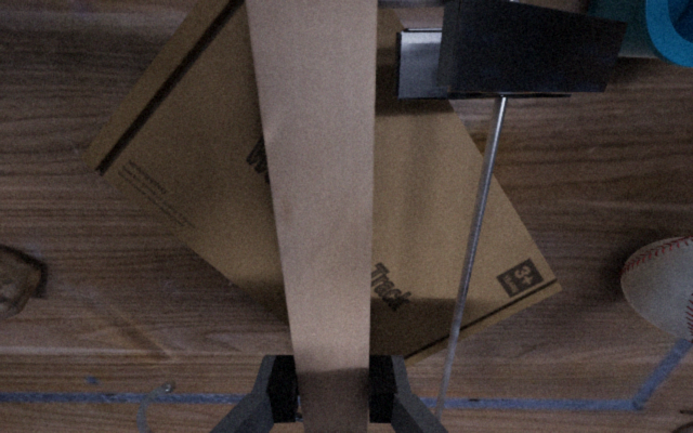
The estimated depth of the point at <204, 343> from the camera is 255 mm.
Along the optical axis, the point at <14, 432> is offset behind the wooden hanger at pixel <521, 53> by 273 mm.
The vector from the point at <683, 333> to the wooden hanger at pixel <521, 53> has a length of 245 mm.
